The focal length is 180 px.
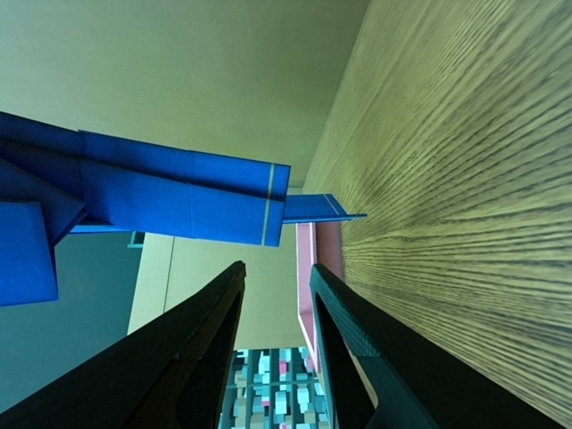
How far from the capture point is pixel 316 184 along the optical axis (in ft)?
2.162

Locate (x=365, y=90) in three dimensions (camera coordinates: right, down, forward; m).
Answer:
(0.136, -0.212, 0.304)

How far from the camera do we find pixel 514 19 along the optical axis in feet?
0.378

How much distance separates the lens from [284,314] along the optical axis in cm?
81.8

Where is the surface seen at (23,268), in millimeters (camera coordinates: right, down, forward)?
(-182, 37, 124)

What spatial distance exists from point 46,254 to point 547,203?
0.322 meters

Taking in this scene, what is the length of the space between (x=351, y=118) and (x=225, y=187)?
1.055 feet

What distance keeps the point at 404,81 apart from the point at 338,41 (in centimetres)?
21.8

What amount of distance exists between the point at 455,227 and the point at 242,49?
1.487 ft

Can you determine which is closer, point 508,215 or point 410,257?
point 508,215

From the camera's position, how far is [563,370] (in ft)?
0.313

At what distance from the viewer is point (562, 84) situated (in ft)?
0.316

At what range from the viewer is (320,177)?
0.596 m

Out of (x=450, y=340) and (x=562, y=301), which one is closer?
(x=562, y=301)

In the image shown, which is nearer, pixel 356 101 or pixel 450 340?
pixel 450 340

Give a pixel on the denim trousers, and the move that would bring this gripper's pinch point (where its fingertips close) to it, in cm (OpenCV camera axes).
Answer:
(34,177), offset (-16.3, -5.6, 2.1)

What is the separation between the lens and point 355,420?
60mm

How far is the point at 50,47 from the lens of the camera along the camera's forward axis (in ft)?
1.125
